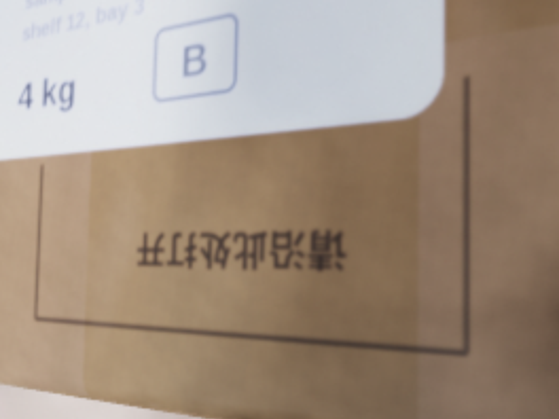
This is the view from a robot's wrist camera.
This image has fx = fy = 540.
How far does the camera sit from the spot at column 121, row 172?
7.5cm
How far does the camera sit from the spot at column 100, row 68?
7.9cm
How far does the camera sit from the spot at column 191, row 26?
7.2cm
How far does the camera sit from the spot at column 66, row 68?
8.3cm
